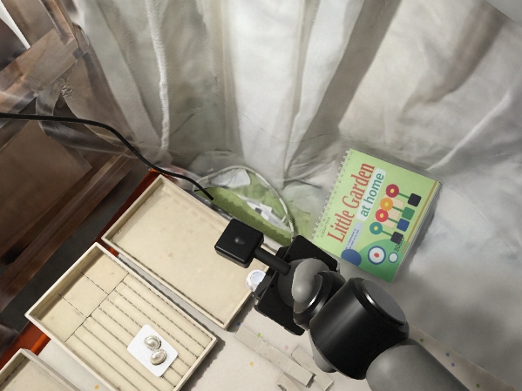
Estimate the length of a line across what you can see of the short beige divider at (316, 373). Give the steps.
Physical size ~ 6.9 cm
Edge pixels: (294, 349), (329, 387)
Size in the image = sqrt((329 - 294)**2 + (387 - 349)**2) = 52 px
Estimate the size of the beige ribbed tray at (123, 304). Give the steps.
Physical size ~ 23.0 cm
Edge pixels: (62, 276), (185, 383)
Size in the image = sqrt((185 - 62)**2 + (383 - 276)**2) = 163 px
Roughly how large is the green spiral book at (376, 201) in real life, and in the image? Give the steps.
Physical size ~ 17.8 cm
Edge pixels: (348, 261), (395, 165)
Size in the image = sqrt((395 - 348)**2 + (261 - 165)**2) = 107 px
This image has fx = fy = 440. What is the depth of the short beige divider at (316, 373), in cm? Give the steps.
Distance = focal length * physical size / size in the image = 440 * 6.9 / 52 = 58.4 cm
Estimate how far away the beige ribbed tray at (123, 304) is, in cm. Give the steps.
Distance = focal length * physical size / size in the image = 440 * 23.0 / 163 = 62.1 cm
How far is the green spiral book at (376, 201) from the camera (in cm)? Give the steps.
Distance = focal length * physical size / size in the image = 440 * 17.8 / 107 = 73.2 cm
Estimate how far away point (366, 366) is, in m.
0.340
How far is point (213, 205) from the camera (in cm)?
70.0
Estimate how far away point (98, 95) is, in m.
0.572
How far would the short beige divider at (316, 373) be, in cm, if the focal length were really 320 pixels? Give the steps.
Distance = focal length * physical size / size in the image = 320 * 6.9 / 52 = 42.5 cm
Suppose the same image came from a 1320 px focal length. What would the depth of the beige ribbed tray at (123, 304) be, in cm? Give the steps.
Distance = focal length * physical size / size in the image = 1320 * 23.0 / 163 = 186.3 cm
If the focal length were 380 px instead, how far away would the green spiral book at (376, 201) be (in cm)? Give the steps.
Distance = focal length * physical size / size in the image = 380 * 17.8 / 107 = 63.2 cm
